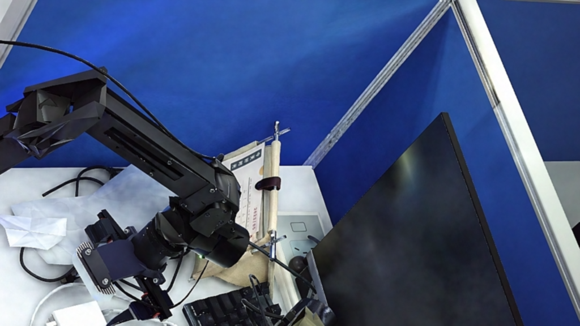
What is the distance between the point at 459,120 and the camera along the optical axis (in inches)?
90.90

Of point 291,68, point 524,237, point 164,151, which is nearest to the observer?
point 164,151

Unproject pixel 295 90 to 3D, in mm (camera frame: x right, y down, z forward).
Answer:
(8, -106, 2428)

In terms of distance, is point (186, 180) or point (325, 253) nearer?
point (186, 180)

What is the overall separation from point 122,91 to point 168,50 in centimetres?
10.3

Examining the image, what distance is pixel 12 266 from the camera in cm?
229.4

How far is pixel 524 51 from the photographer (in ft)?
8.292

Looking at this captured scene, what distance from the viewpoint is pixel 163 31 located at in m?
2.197

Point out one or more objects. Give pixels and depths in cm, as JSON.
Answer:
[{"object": "black cable", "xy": [109, 169], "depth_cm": 244.4}, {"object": "white charging cable", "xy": [62, 286], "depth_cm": 229.2}]

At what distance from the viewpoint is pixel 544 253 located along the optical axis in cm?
215.8

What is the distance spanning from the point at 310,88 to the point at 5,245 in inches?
19.47

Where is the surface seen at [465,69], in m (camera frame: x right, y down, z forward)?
(0.241, -0.128, 2.296)

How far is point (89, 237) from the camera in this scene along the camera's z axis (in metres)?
2.189

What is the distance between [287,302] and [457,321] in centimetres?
44.4

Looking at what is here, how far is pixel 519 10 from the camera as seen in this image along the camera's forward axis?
2416mm

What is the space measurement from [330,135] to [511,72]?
29.5cm

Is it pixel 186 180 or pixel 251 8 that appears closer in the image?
pixel 186 180

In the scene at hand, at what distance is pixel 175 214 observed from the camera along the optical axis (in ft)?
6.953
